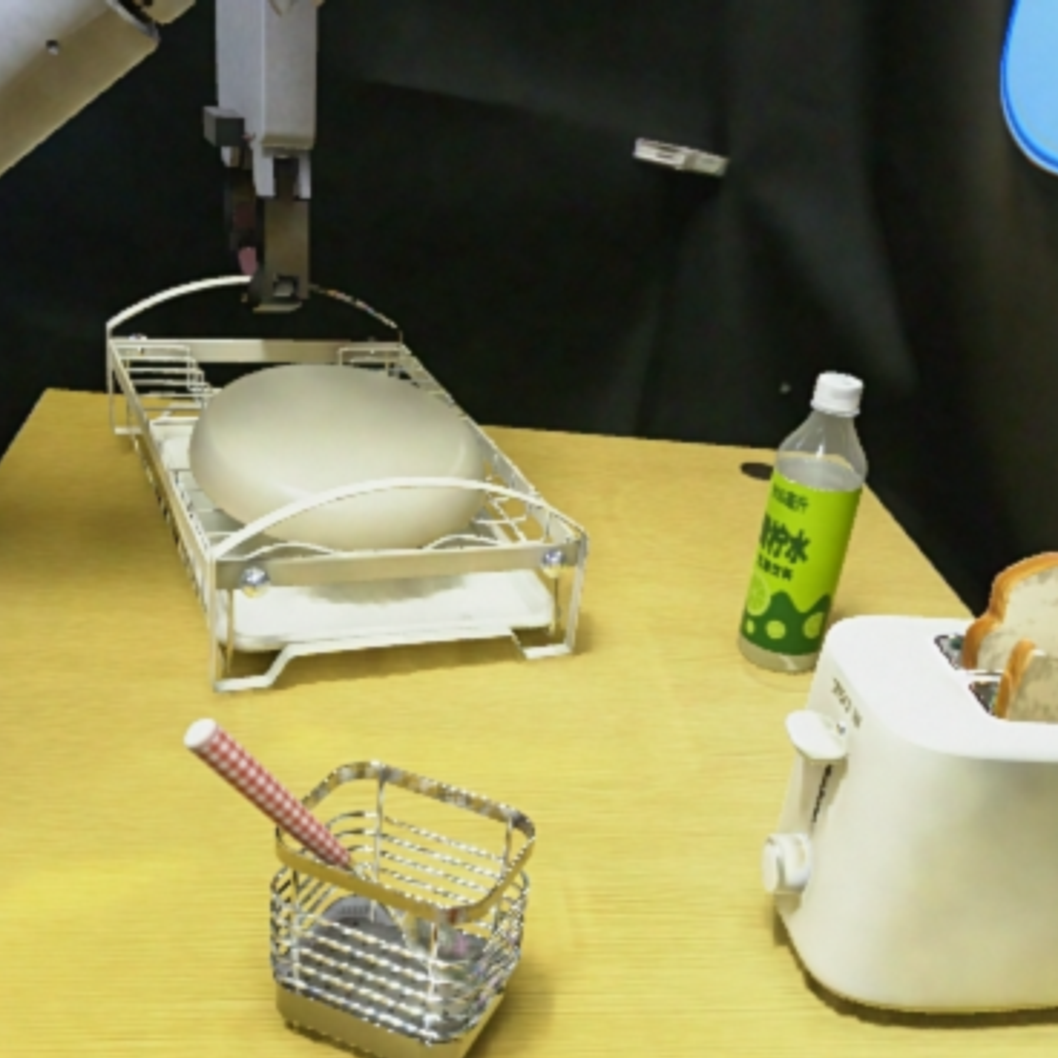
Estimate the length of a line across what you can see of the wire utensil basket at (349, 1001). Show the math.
Actual size: about 12.1 cm
Edge pixels: (348, 1043), (434, 782)
Apparent size = sqrt((434 - 348)^2 + (1043 - 782)^2) = 275 px
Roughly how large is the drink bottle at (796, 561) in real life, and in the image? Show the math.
Actual size: about 19.0 cm
Edge pixels: (770, 669), (834, 411)
Apparent size = sqrt((834 - 770)^2 + (669 - 411)^2) = 266 px
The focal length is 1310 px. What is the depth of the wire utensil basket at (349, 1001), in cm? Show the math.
Distance from the camera = focal length * actual size / apparent size = 1310 * 12.1 / 275 = 57.6 cm
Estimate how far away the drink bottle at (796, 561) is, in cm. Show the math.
Distance from the camera = focal length * actual size / apparent size = 1310 * 19.0 / 266 = 93.6 cm
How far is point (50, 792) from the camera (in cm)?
71.7
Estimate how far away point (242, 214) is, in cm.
110.7
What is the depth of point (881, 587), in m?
1.115
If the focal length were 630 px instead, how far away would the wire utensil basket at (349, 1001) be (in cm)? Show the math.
Distance from the camera = focal length * actual size / apparent size = 630 * 12.1 / 275 = 27.7 cm
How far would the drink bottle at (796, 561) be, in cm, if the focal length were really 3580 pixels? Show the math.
Distance from the camera = focal length * actual size / apparent size = 3580 * 19.0 / 266 = 255.7 cm
